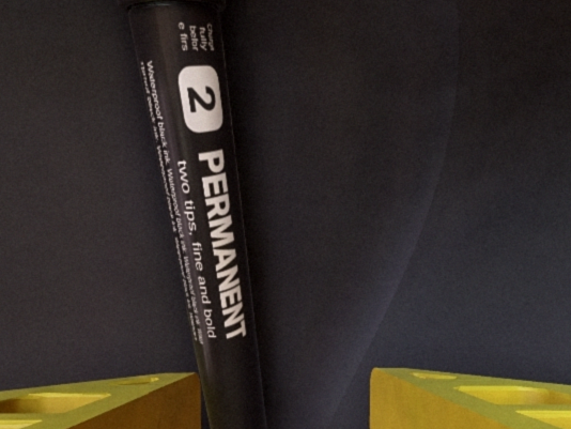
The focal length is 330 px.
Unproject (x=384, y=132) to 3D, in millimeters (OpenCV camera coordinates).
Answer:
(21, -18, 70)

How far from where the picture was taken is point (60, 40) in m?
0.051

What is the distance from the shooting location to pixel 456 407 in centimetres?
3.3

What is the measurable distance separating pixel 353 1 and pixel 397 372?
0.064 m

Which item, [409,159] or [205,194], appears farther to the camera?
[409,159]

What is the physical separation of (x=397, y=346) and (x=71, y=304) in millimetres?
72

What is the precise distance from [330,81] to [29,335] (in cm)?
7.6

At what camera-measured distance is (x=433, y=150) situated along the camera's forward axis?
0.073 m

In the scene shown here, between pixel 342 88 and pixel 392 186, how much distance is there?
26 millimetres

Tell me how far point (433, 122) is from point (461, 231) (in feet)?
0.079

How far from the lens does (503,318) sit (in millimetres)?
61

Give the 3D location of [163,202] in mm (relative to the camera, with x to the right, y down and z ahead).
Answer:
(-23, -2, 64)

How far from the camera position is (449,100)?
0.068 meters

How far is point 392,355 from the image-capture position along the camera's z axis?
82mm

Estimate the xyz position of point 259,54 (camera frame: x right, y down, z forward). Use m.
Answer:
(-0.005, -0.029, 0.058)

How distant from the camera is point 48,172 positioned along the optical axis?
57mm

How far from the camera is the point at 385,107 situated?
6.8cm

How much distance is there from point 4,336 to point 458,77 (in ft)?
0.336

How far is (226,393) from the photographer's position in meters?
0.067

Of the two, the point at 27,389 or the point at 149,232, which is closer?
the point at 27,389
